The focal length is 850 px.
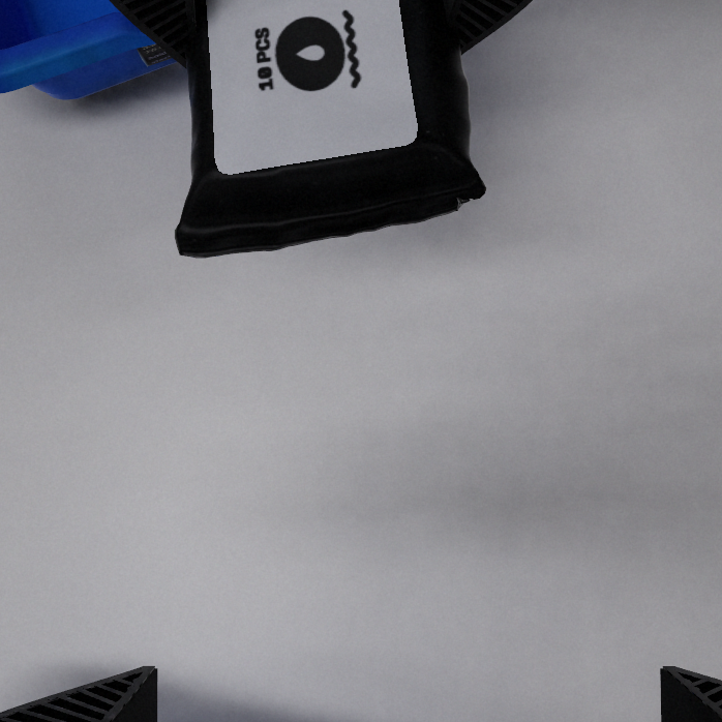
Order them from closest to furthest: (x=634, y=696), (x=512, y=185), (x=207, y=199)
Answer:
(x=207, y=199)
(x=634, y=696)
(x=512, y=185)

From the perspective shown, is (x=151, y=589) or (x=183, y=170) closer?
(x=151, y=589)

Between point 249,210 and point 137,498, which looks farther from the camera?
point 137,498

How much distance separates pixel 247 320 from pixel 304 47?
0.179 metres

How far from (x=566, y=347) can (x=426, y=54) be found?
7.38 inches

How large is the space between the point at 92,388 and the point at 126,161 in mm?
110

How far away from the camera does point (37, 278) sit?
0.399 m

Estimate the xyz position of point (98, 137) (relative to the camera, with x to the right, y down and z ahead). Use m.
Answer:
(-0.126, -0.108, 0.409)

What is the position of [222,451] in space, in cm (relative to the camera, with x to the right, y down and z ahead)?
(-6.2, 4.1, 38.3)

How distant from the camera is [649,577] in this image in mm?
370

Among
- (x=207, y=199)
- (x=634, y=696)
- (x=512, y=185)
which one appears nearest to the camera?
(x=207, y=199)

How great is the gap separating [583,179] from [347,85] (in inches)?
8.03

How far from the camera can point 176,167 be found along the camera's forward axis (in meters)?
0.406

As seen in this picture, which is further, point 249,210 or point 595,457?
point 595,457

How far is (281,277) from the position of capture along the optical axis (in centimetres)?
39.6

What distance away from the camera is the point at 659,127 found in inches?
15.86

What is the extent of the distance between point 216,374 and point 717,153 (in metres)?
0.254

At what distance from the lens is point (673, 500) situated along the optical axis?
1.230ft

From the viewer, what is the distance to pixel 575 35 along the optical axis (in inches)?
16.20

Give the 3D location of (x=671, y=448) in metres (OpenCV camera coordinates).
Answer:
(0.138, 0.039, 0.379)

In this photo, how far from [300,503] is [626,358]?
0.526ft

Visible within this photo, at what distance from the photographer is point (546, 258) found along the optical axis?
39.4 centimetres

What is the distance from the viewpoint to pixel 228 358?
1.280 ft
